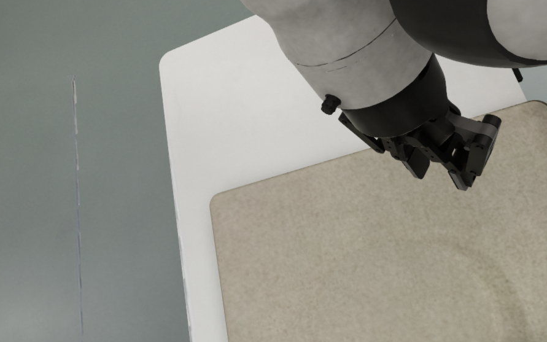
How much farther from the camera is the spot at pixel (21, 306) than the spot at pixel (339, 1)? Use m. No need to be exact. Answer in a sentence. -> The front-to-back separation from the spot at pixel (339, 1) back to the spot at pixel (21, 306) is 1.6 m.
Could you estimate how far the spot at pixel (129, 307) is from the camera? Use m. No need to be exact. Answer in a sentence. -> From the lens, the spot at pixel (129, 307) is about 1.6 m away.
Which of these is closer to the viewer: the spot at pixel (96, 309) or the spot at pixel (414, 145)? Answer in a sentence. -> When the spot at pixel (96, 309) and the spot at pixel (414, 145) are compared by distance to the camera, the closer is the spot at pixel (414, 145).
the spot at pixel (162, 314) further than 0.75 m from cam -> yes
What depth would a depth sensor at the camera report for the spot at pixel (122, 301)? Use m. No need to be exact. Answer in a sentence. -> Along the camera's viewing axis, the spot at pixel (122, 301) is 1.6 m out.
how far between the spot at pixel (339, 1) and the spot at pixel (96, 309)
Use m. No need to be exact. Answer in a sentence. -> The straight-line distance between the spot at pixel (339, 1) and the spot at pixel (96, 309) is 1.7 m.
